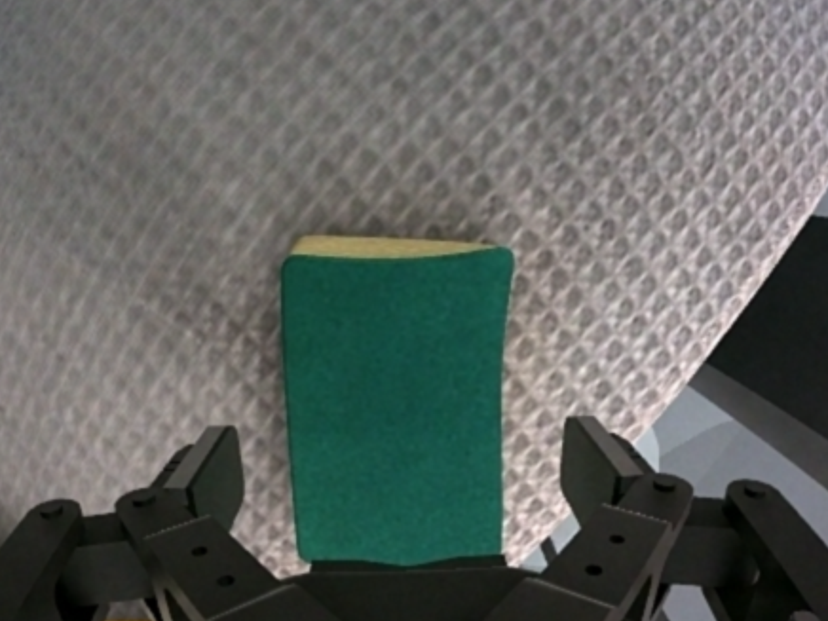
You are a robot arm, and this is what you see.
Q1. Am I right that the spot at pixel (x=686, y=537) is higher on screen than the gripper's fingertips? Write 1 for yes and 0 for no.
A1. 0.

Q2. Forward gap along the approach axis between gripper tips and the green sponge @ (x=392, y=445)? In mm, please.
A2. 7 mm in the pointing direction.

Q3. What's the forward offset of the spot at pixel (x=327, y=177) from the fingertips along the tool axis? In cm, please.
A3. The spot at pixel (x=327, y=177): 3.4 cm.

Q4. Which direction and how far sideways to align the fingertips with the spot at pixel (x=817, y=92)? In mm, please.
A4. Roughly 152 mm right.

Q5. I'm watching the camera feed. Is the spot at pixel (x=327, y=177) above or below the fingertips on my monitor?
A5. In the image, the spot at pixel (x=327, y=177) is above the fingertips.

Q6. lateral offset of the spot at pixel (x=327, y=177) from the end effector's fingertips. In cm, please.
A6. 2.2 cm left or so.

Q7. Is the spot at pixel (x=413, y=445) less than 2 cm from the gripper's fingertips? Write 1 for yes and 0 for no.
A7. 1

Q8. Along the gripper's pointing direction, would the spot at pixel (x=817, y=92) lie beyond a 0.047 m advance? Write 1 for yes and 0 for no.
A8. 0

